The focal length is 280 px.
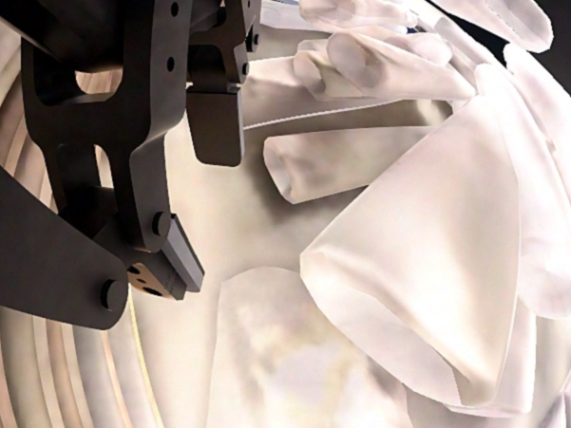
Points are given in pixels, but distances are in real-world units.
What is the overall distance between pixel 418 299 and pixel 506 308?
44 mm

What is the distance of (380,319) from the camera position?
89mm

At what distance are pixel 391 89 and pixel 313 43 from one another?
175mm

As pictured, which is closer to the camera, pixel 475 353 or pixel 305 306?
pixel 475 353

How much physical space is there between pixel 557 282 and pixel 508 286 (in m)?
0.117

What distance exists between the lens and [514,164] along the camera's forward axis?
0.153 meters

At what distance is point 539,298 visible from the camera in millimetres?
137

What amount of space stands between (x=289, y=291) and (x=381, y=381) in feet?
0.266

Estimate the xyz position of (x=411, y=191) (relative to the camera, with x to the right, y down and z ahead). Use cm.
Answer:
(4.5, -0.8, 9.4)

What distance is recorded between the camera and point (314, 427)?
110 millimetres

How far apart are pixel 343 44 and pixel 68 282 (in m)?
0.156

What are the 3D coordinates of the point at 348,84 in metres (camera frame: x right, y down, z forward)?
(0.043, -0.091, 0.179)

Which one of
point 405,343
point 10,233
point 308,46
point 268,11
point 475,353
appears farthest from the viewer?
point 268,11

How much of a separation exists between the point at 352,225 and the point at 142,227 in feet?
0.194

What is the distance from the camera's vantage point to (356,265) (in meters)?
0.070

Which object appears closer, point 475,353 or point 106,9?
point 106,9

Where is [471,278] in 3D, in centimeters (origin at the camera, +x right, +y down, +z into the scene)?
(5.9, 2.1, 7.5)

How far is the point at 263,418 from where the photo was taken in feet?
0.347

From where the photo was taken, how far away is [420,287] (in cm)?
6.8

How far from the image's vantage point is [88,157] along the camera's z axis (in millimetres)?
51

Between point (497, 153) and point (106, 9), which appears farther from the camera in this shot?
point (497, 153)

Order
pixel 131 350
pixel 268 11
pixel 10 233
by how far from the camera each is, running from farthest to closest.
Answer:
pixel 268 11
pixel 131 350
pixel 10 233

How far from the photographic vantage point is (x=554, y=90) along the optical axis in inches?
5.34
